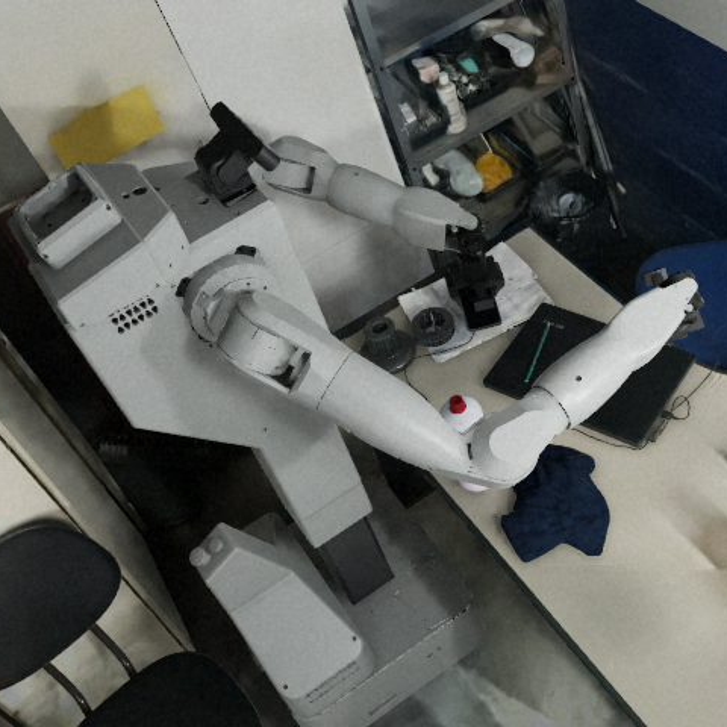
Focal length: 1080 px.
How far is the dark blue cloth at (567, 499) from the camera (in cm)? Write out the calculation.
Actual span ~ 17.5 cm
Endpoints: (513, 506), (603, 496)
Span in pixels = sqrt((603 - 513)**2 + (506 - 496)**2) = 91 px
Depth = focal length * actual span / span in pixels = 1080 * 17.5 / 91 = 207.7 cm
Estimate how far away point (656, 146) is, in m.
3.204
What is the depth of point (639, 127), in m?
3.228
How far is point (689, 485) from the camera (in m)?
2.095
